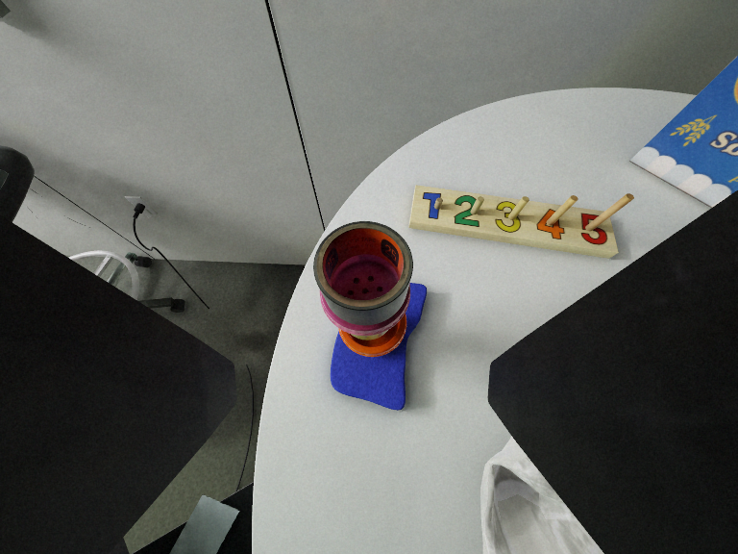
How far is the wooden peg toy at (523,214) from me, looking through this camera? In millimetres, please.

303 mm

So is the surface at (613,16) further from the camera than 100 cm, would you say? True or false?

false

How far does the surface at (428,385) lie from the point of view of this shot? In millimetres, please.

240 mm

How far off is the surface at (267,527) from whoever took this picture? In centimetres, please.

19.9 cm

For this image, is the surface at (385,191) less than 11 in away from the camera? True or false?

false

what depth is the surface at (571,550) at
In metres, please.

0.128 m

